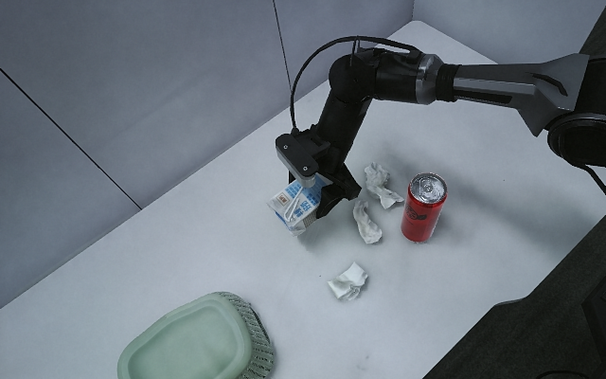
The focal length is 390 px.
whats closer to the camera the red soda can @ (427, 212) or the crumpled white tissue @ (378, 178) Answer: the red soda can
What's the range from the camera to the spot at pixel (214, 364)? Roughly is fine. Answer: 0.53 m
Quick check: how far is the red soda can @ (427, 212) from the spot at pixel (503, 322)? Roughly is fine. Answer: 0.95 m
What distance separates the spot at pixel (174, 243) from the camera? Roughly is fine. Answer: 0.75 m
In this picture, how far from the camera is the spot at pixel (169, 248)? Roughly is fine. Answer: 0.75 m
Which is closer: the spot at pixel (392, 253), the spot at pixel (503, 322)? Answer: the spot at pixel (392, 253)
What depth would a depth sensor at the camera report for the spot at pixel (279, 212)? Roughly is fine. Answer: 0.61 m
